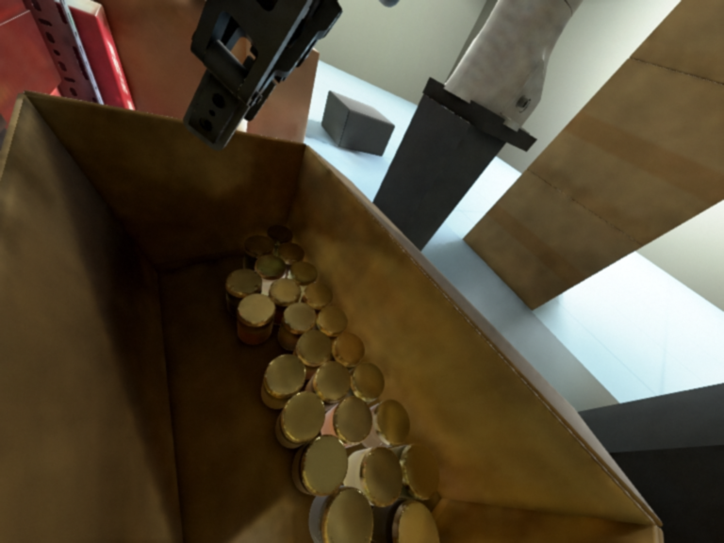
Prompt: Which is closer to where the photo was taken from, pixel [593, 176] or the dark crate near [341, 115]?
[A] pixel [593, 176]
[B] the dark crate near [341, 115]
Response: A

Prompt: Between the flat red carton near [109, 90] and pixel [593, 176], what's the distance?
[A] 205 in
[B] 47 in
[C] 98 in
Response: B

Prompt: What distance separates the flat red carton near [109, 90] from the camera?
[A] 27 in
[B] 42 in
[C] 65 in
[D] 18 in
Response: D

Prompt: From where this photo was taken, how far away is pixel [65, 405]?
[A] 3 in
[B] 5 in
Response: B

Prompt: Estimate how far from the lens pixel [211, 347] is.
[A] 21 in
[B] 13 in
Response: B

